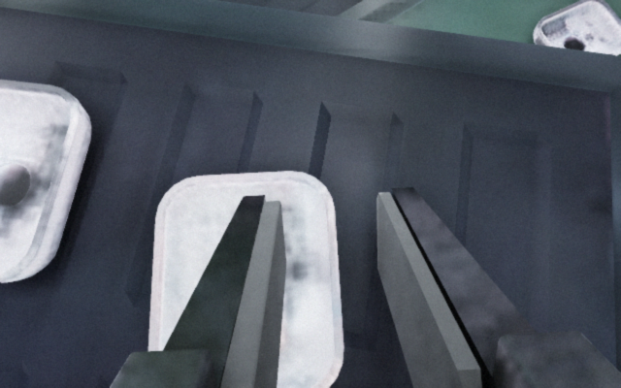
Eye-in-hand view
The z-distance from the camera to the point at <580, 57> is 96 mm.
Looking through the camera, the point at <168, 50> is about 102 mm away.
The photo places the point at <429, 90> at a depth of 97 mm.
